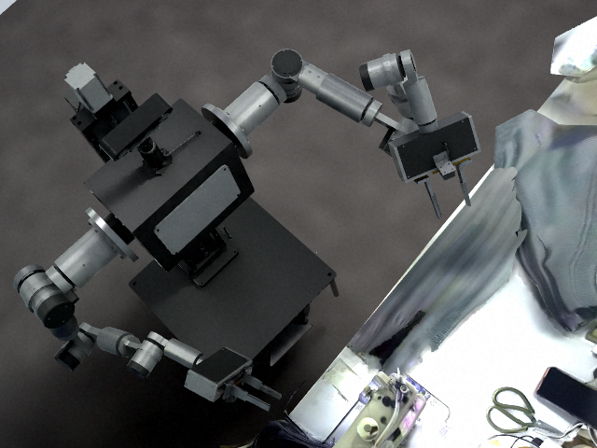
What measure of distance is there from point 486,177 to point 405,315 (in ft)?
1.388

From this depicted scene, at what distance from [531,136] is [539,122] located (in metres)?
0.046

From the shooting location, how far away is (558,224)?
1.733 metres

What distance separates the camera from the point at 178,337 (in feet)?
7.483

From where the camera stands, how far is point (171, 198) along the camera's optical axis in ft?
4.941

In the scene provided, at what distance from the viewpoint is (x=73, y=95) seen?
5.305ft

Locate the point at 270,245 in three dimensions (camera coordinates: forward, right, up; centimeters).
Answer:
(236.8, -9.4, -6.9)

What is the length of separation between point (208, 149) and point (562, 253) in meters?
0.857

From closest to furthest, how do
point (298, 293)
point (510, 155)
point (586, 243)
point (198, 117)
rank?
point (198, 117) → point (586, 243) → point (510, 155) → point (298, 293)

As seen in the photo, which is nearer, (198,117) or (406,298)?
(198,117)

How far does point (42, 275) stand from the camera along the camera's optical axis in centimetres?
154.9

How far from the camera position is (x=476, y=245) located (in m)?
1.805

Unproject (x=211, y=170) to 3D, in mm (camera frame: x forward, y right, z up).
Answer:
(1549, -188, 116)

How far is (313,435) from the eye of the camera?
5.512ft

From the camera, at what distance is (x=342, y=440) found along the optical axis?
145.9cm

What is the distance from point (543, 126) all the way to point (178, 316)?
1240 mm

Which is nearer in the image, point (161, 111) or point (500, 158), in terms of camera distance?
point (161, 111)
